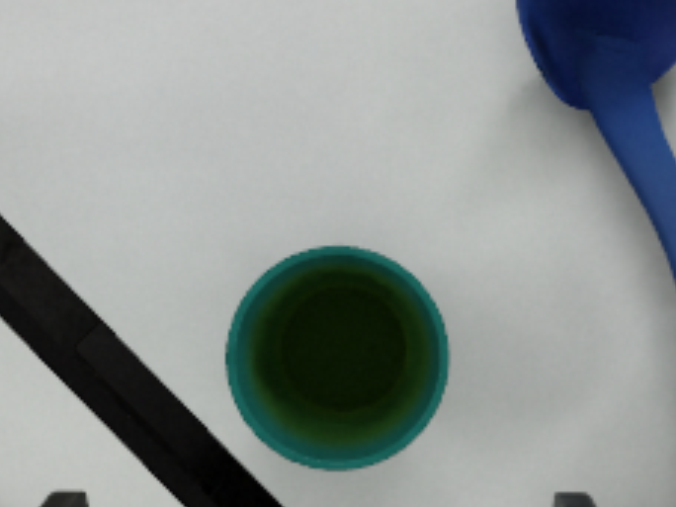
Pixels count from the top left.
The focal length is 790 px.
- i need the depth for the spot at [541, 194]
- 313 millimeters
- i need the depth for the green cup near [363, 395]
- 306 millimeters
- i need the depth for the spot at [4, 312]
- 312 millimeters
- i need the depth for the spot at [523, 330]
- 309 millimeters
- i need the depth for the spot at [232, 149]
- 319 millimeters
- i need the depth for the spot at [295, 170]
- 317 millimeters
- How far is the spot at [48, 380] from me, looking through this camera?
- 304 millimeters
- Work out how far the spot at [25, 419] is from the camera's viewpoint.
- 303 millimeters
